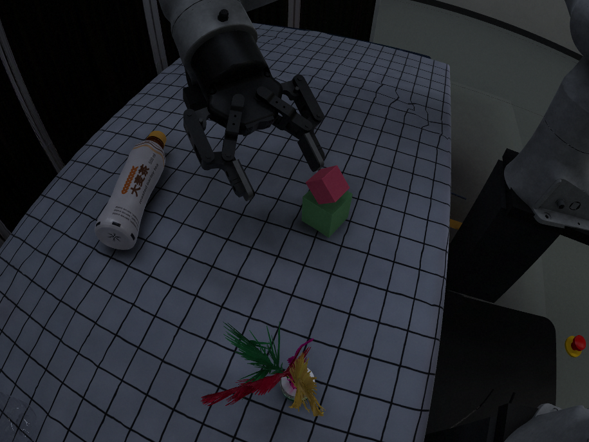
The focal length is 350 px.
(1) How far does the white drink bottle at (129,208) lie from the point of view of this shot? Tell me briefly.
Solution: The camera sees the white drink bottle at (129,208) at a depth of 452 mm.
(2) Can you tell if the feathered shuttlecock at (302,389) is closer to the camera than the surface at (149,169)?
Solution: Yes
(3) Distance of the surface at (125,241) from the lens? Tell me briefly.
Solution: From the viewpoint of this photo, the surface at (125,241) is 454 mm away.
